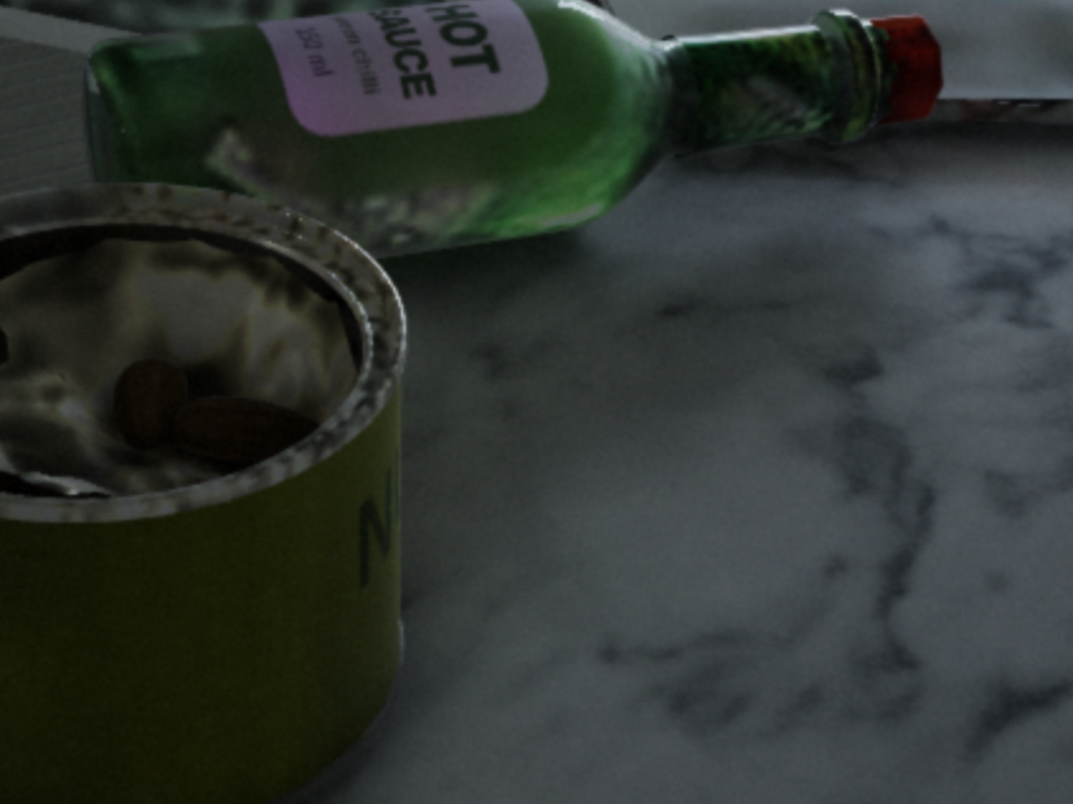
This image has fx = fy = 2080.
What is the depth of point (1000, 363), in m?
0.41
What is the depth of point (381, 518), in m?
0.30
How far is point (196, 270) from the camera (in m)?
0.32
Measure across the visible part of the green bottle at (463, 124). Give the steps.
Real span: about 17.1 cm
Edges: (88, 164), (897, 78)
Apparent span = sqrt((897 - 88)^2 + (164 - 78)^2) = 814 px
